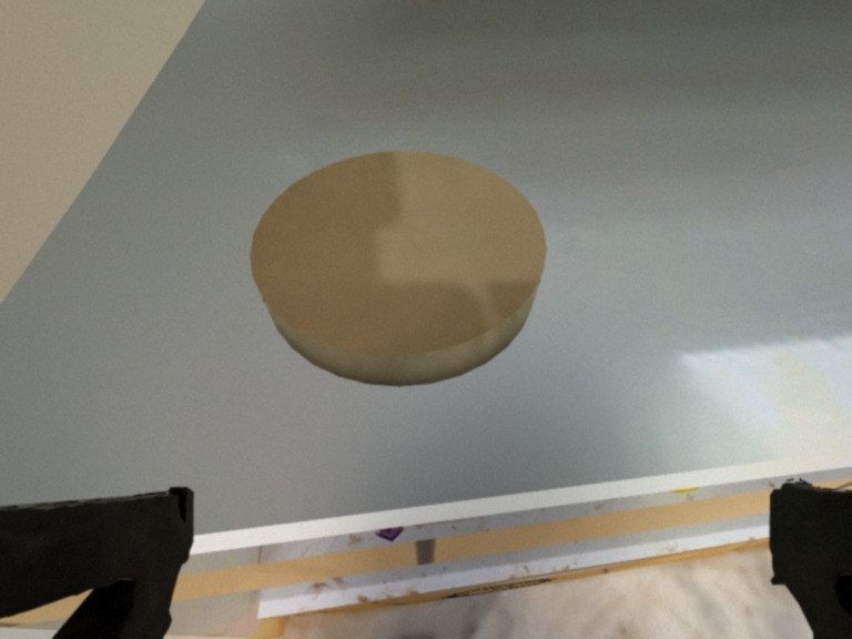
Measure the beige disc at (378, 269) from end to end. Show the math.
Actual span ≈ 9.3 cm
Opposite edges: (255, 281), (545, 255)
Apparent span = √((545 − 255)² + (281 − 255)²) = 291 px
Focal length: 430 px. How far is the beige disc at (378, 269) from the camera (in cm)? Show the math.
Distance = focal length × actual span / apparent span = 430 × 9.3 / 291 = 13.7 cm
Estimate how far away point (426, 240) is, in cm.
14.7
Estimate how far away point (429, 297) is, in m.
0.131
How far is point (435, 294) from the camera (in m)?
0.132
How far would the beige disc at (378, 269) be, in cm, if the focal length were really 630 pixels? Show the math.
Distance = focal length × actual span / apparent span = 630 × 9.3 / 291 = 20.1 cm
